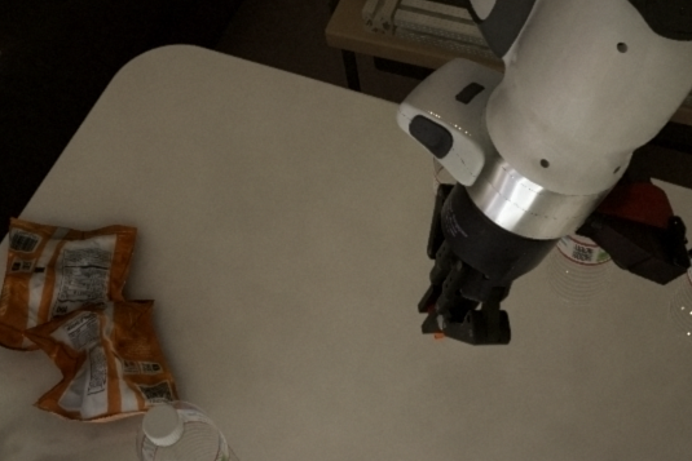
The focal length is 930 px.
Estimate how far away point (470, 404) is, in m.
0.87
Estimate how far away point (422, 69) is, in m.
1.18
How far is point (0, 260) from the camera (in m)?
0.99
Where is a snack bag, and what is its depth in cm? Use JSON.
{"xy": [47, 256], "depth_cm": 94.4}
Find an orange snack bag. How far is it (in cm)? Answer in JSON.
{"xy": [111, 389], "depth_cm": 84.3}
